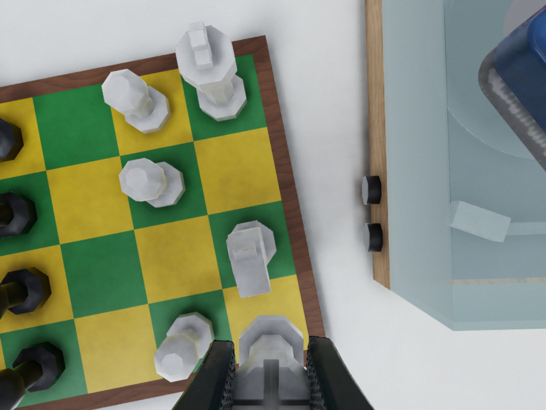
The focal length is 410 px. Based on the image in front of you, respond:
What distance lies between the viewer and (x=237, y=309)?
0.648 ft

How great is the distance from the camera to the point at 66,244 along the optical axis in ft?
0.650

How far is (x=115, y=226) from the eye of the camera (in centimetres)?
19.8

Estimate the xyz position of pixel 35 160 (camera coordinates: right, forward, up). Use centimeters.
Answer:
(-11.4, 19.9, 2.1)

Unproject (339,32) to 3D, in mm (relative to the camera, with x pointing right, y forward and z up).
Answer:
(34, 211, 88)

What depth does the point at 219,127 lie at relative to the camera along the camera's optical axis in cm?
19.9

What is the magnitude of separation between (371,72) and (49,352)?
7.87 inches

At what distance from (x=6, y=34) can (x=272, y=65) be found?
136 millimetres

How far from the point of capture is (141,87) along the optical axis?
0.163 metres

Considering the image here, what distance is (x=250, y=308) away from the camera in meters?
0.198

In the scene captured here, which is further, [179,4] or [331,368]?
[179,4]

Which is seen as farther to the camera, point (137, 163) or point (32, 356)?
point (32, 356)

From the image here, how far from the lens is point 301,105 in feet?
0.689

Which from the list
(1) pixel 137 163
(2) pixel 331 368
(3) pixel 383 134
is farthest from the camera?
(3) pixel 383 134

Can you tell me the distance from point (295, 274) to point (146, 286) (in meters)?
0.071

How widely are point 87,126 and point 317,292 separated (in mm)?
138

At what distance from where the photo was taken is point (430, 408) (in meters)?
0.207
